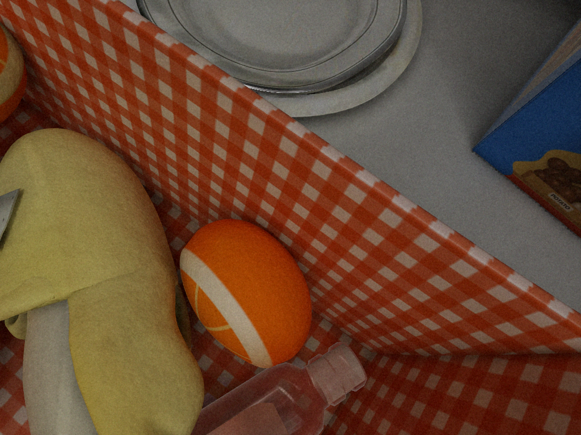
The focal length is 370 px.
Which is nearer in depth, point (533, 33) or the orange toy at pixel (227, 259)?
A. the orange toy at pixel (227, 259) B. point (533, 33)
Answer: A
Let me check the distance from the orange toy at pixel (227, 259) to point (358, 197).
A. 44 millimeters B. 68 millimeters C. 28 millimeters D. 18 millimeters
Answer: A
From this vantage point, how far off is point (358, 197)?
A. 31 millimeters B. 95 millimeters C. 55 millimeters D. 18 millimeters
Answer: B
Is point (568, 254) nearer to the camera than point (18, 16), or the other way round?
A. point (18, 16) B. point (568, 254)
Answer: A
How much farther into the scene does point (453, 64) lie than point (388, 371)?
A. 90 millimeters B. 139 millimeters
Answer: A
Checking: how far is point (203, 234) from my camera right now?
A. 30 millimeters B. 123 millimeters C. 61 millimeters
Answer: B
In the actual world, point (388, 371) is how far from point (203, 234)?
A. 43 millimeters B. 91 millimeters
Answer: B
